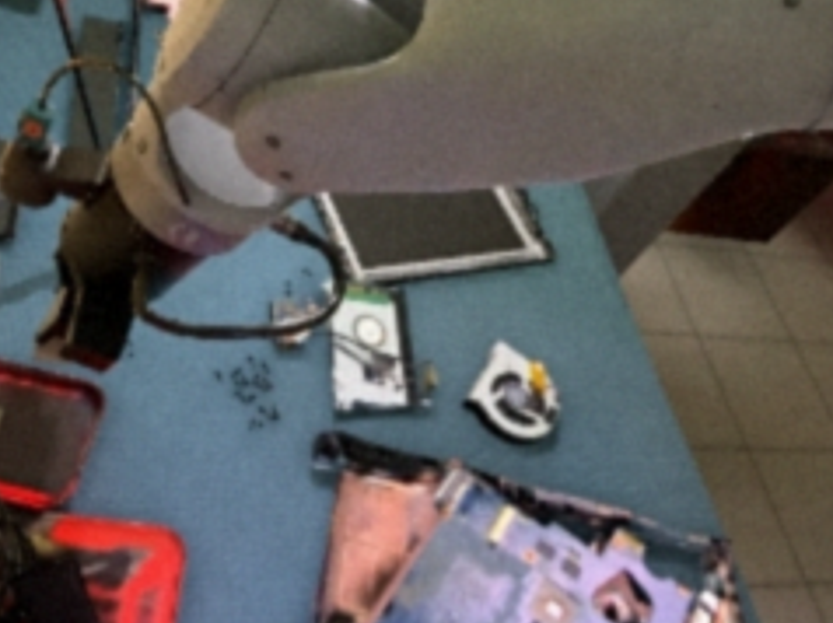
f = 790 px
the cooling fan, width
(in centimeters) Answer in JSON.

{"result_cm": 6.8}

What's the depth of the cooling fan in this frame? (in centimeters) Answer in JSON.

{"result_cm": 62.4}

